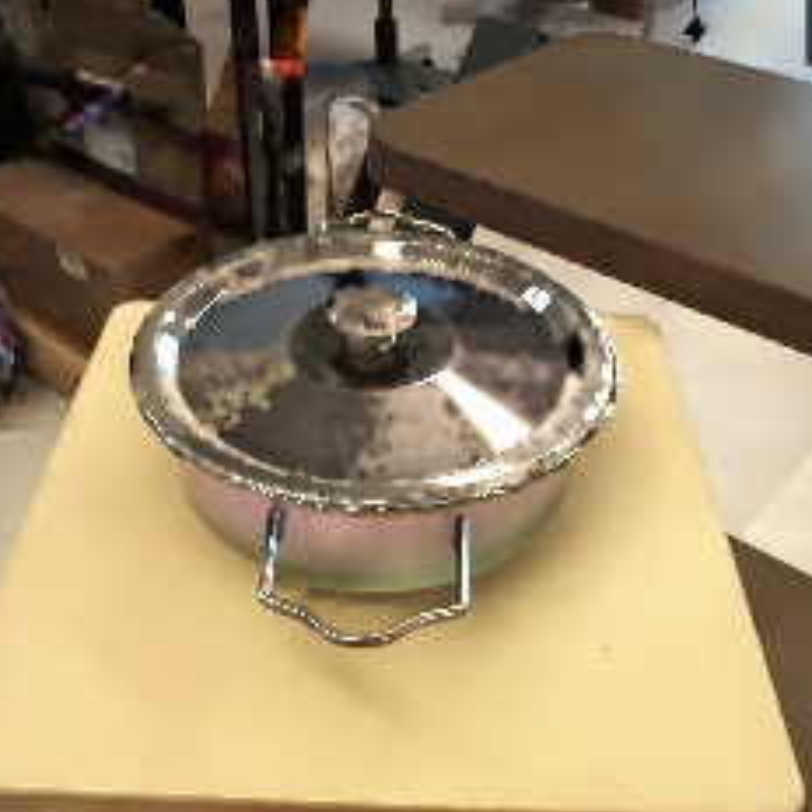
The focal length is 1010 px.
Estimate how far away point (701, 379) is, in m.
1.674
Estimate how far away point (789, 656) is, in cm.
32.7
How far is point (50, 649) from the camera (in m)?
0.188
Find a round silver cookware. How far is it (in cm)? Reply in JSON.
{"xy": [383, 330], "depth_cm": 19.8}
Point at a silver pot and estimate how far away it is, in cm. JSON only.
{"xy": [323, 533], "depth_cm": 18.4}
